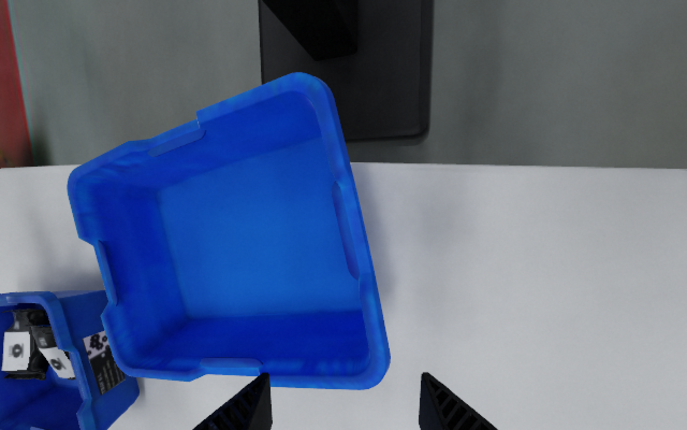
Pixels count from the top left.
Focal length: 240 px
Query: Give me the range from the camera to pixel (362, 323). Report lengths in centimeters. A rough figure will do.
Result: around 23 cm
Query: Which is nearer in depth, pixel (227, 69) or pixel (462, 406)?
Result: pixel (462, 406)
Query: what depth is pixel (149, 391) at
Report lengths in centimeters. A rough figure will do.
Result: around 39 cm
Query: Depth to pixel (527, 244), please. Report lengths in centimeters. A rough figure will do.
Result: around 20 cm
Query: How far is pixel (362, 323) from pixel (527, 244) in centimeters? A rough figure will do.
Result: around 16 cm
